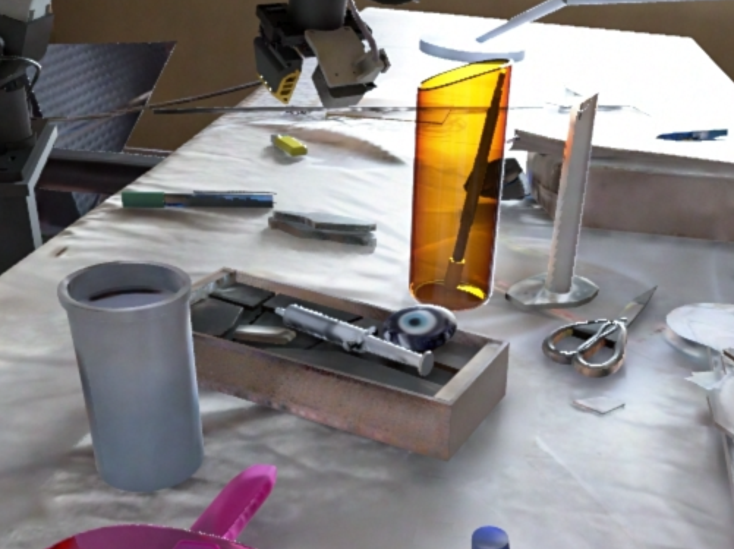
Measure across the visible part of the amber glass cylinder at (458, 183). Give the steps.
Physical size ≈ 6.7 cm
Opposite edges: (413, 179), (502, 187)
Size in the image = √((502 − 413)² + (187 − 179)²) = 89 px
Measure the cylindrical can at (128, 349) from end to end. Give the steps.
Physical size ≈ 12.2 cm
Opposite edges: (122, 260), (139, 491)
Size in the image = √((139 − 122)² + (491 − 260)²) = 232 px
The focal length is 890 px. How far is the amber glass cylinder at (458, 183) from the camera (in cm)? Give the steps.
Distance from the camera = focal length × physical size ÷ size in the image = 890 × 6.7 ÷ 89 = 67.0 cm
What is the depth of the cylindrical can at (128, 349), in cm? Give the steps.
Distance from the camera = focal length × physical size ÷ size in the image = 890 × 12.2 ÷ 232 = 46.8 cm
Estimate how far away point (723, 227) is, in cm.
86.7
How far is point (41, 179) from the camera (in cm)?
126.6
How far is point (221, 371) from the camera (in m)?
0.554
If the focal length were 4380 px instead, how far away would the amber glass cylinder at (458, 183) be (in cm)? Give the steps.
Distance from the camera = focal length × physical size ÷ size in the image = 4380 × 6.7 ÷ 89 = 329.7 cm
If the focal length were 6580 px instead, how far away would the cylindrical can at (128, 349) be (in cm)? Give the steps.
Distance from the camera = focal length × physical size ÷ size in the image = 6580 × 12.2 ÷ 232 = 346.0 cm
